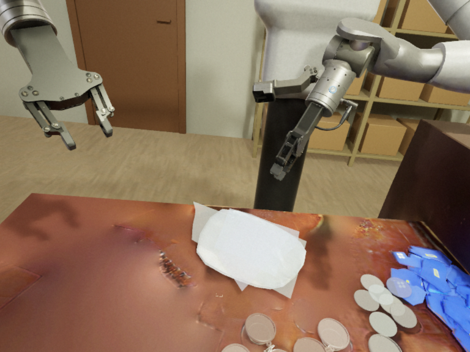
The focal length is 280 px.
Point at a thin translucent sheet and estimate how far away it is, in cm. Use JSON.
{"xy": [248, 231], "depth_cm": 51.9}
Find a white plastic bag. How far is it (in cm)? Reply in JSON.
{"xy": [290, 271], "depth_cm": 45.4}
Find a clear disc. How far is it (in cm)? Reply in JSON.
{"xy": [379, 296], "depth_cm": 43.5}
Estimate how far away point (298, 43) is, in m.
0.612
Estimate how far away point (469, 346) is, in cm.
37.7
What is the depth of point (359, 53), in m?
0.500
